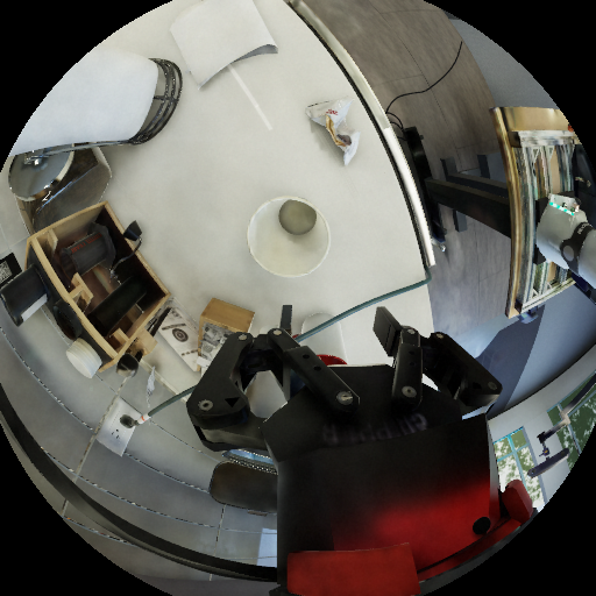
quick q: the black container at pixel (45, 288) under 0.08 m from the cam?

No.

How do the paper towel sheet at pixel (199, 68) and the black wire holder at pixel (132, 140) compare, which is closer to the camera?

The paper towel sheet.

which is deeper the point at (318, 411) or the point at (473, 243)

The point at (473, 243).

